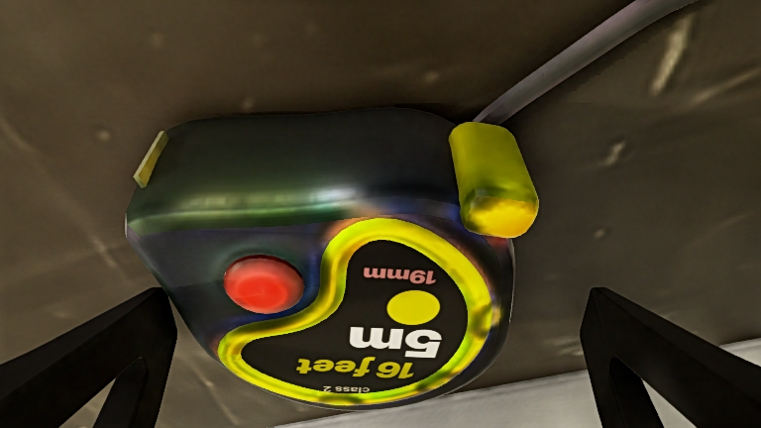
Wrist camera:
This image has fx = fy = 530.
1. How far is point (267, 103) in front of your fingers, counting only the direction they point? Roughly is fine.
Looks like 2 cm.
2. how far do the fingers have to go forward to get to point (4, 271)
Roughly is fine.
I'd say 3 cm.
3. which direction should the robot hand go, and how much, to face point (267, 103) straight on
Roughly is fine.
Move 2 cm to the left and 4 cm up.
4. Tell me whether point (4, 271) sits left of the fingers.
Yes
5. Compared with the jaws, is point (194, 383) on the left or the right?
Looks like left.
